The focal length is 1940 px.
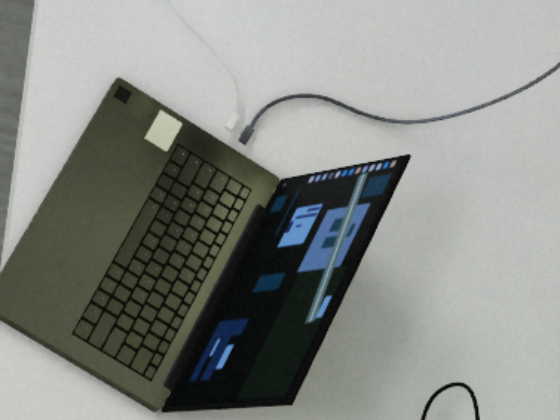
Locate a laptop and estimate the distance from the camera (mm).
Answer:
[152,247], 2329 mm

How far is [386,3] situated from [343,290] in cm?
56.9

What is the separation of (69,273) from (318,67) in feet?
1.51

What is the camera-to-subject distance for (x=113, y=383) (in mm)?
2260

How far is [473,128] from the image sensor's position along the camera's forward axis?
257.8cm

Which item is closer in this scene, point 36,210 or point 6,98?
point 36,210

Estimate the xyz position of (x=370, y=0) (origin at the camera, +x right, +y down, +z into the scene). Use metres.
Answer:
(0.121, -0.280, 2.582)

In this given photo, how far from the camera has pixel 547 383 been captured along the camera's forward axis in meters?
2.50

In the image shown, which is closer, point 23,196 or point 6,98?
point 23,196

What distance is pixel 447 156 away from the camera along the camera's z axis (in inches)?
100.35

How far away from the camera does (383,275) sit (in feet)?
8.06

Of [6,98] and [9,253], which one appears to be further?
[6,98]

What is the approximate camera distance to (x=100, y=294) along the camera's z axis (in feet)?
7.50

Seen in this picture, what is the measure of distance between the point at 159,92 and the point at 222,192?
0.15 m

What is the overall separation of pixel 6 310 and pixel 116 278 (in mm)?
140

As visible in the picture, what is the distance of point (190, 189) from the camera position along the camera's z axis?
2.37 m

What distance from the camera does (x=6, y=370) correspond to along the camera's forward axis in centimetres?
223.2

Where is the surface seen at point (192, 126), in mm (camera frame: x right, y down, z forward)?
(-108, -103, 2402)
